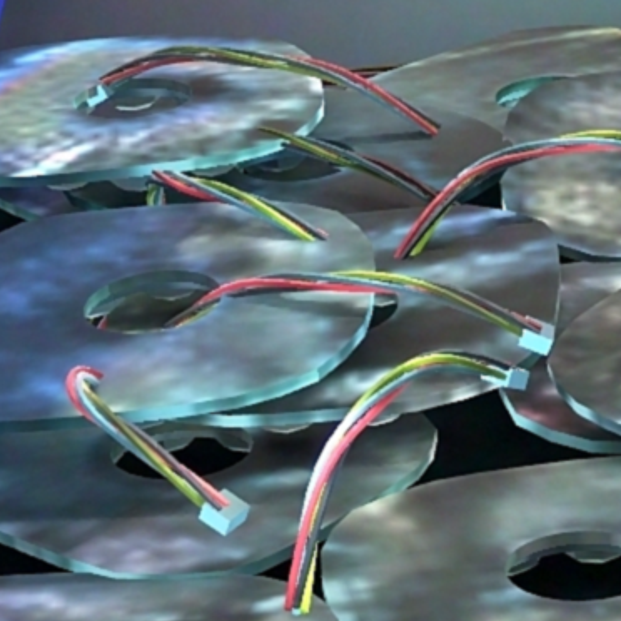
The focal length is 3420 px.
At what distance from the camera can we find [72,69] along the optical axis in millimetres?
515

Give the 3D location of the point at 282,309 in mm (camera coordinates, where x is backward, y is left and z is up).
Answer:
(-421, 3, 0)

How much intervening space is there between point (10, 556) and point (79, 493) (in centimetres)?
1.2

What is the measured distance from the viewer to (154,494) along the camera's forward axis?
40.9cm

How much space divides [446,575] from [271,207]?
0.07 metres

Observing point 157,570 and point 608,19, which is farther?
point 608,19

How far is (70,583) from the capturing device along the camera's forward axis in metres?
0.39

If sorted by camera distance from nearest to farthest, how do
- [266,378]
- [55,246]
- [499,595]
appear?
[499,595] < [266,378] < [55,246]

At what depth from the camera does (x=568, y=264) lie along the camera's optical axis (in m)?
0.47

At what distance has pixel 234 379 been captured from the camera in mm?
406

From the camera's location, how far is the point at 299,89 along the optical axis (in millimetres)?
498

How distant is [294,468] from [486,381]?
2.5 cm

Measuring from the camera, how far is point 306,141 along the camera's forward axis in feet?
1.57

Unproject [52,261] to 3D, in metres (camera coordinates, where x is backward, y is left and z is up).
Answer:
(-0.442, 0.033, 0.006)

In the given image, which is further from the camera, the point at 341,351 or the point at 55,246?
the point at 55,246

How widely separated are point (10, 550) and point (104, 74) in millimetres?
113

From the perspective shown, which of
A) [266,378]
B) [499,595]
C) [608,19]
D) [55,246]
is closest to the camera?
[499,595]

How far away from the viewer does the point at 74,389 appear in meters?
0.39

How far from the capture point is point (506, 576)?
383mm

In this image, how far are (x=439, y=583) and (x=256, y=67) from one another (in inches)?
5.71

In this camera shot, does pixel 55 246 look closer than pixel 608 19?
Yes

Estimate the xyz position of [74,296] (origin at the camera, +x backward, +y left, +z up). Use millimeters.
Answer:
(-432, 30, 2)
